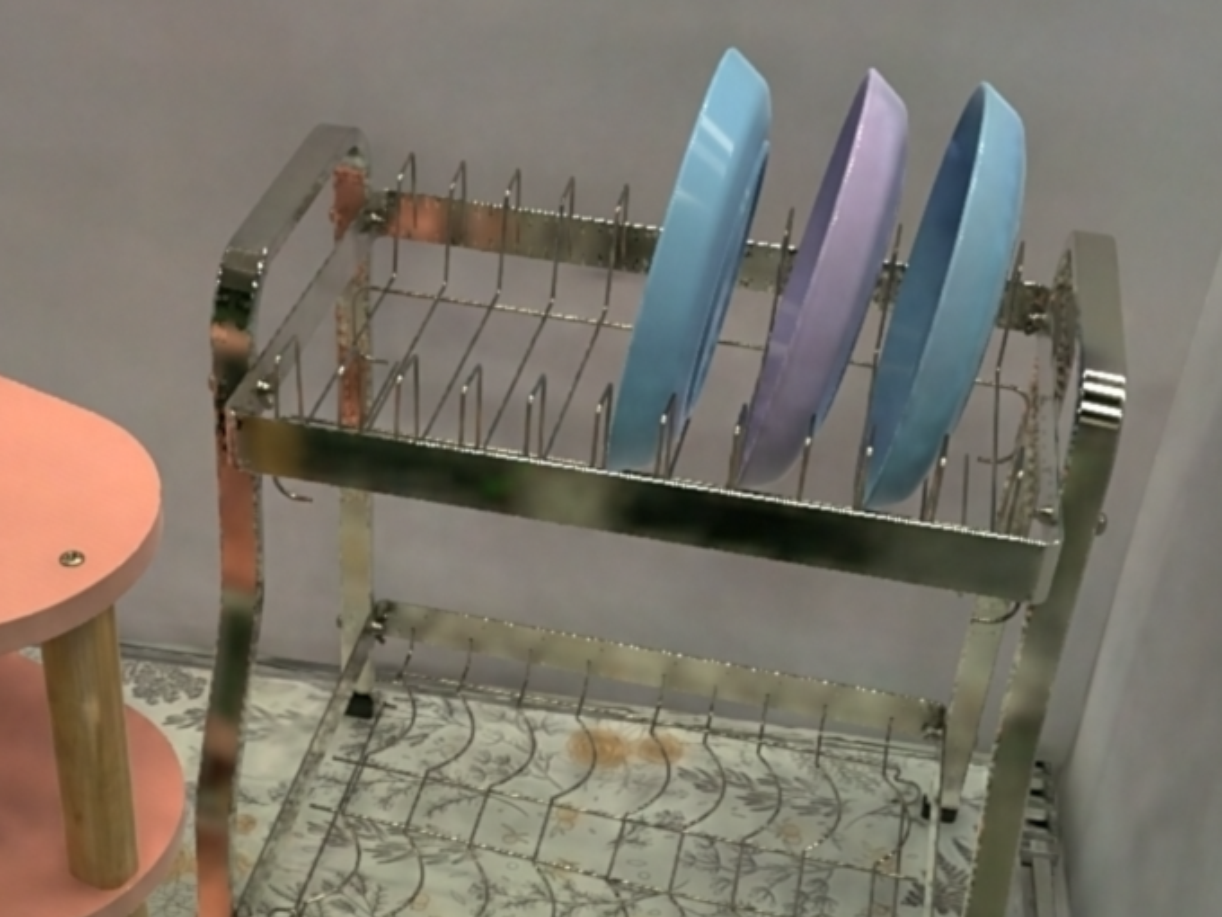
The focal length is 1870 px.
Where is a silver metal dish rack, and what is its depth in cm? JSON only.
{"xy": [998, 552], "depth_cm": 77.9}
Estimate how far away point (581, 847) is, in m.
1.14
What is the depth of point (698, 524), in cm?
80.1
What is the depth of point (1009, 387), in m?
0.95
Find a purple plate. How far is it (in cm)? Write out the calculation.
Location: (814, 378)
Endpoints: (764, 485), (895, 93)
Size in pixels = √((895 − 764)² + (485 − 93)²) = 413 px
Actual size ≈ 17.7 cm
Distance = focal length × actual size / size in pixels = 1870 × 17.7 / 413 = 80.1 cm
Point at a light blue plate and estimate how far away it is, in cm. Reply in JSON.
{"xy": [692, 277], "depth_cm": 77.6}
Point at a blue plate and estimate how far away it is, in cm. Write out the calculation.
Location: (949, 274)
Endpoints: (887, 506), (1008, 103)
Size in pixels = √((1008 − 887)² + (506 − 103)²) = 421 px
Actual size ≈ 17.9 cm
Distance = focal length × actual size / size in pixels = 1870 × 17.9 / 421 = 79.5 cm
